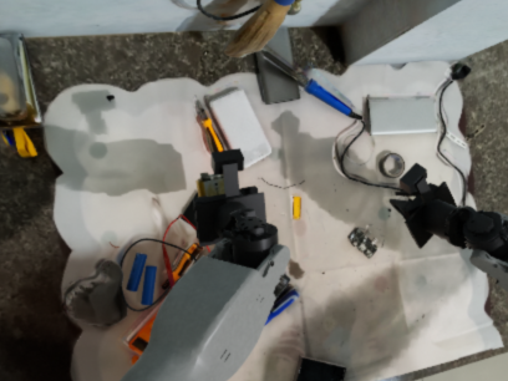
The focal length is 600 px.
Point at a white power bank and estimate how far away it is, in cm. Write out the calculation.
Location: (255, 142)
Endpoints: (224, 94), (257, 161)
Size in the image = √((257 − 224)² + (161 − 94)²) = 75 px
Physical size ≈ 13.3 cm
Distance from the camera = focal length × physical size ÷ size in the image = 600 × 13.3 ÷ 75 = 106.4 cm
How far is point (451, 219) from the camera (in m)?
0.945
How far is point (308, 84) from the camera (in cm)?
113.4
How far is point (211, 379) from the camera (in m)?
0.665
